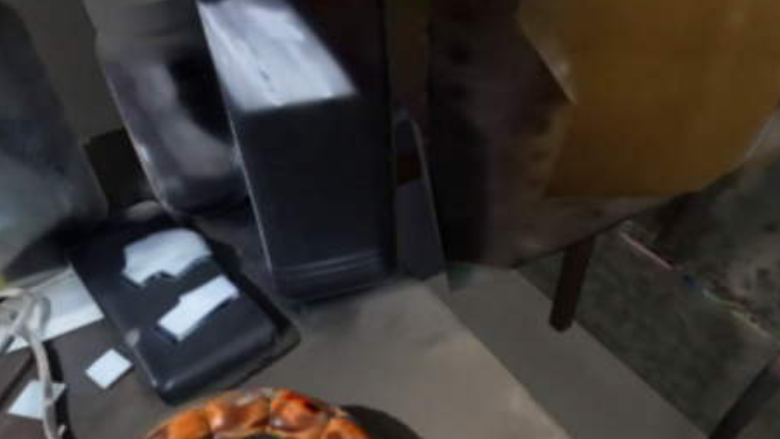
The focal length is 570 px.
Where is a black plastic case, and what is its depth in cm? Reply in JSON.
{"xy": [92, 261], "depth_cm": 33.5}
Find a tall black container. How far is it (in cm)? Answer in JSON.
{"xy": [314, 45], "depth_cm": 22.7}
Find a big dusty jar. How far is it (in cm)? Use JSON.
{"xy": [21, 186], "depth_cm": 30.6}
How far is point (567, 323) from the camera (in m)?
1.498
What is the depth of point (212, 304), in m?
0.304
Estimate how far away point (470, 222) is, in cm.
37.7
